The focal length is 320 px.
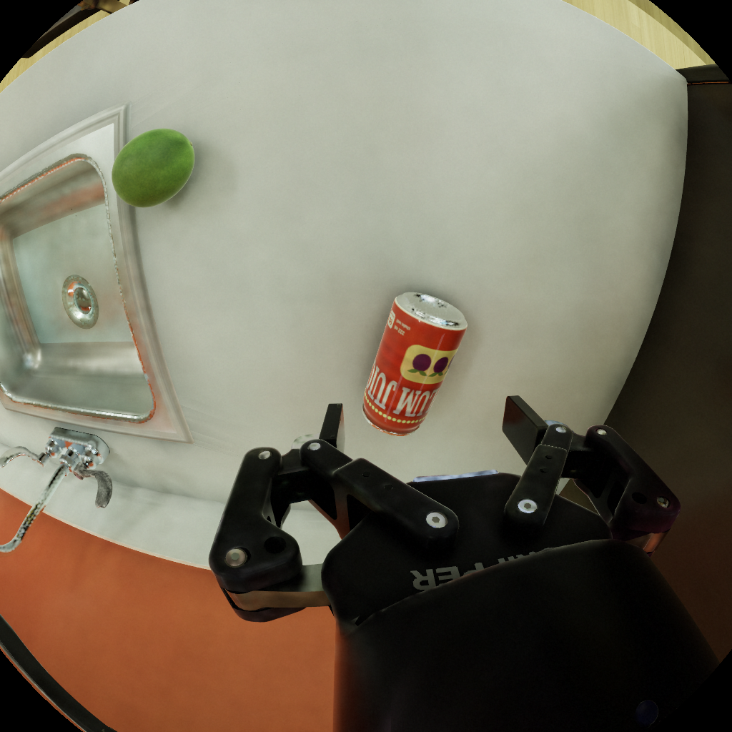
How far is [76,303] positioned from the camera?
350mm

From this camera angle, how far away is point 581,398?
311 mm

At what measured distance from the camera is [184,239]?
0.215 m

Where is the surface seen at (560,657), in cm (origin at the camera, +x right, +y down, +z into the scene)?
(2.3, 3.4, 2.1)

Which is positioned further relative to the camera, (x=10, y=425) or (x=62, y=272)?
(x=10, y=425)

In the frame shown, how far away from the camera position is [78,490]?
1.173 feet

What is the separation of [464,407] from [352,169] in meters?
0.240

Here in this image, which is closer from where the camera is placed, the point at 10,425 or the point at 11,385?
the point at 11,385

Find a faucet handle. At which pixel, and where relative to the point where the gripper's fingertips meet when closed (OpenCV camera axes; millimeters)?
(81, 471), offset (-412, 120, 118)

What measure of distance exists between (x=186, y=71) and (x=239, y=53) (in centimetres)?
4.4

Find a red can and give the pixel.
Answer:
(395, 377)

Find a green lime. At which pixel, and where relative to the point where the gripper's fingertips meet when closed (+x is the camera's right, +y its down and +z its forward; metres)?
(156, 168), offset (-0.162, -0.145, -0.030)

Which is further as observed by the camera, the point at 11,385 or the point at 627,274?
the point at 11,385

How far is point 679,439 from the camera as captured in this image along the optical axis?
0.207 m

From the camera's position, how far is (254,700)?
186mm

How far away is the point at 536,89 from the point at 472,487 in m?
0.274

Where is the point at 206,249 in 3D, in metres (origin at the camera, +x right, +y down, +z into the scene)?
(-0.127, -0.093, 0.221)

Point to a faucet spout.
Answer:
(41, 505)

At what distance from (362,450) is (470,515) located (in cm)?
26.8

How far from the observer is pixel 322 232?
0.220 m

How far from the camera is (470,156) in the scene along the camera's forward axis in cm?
18.9
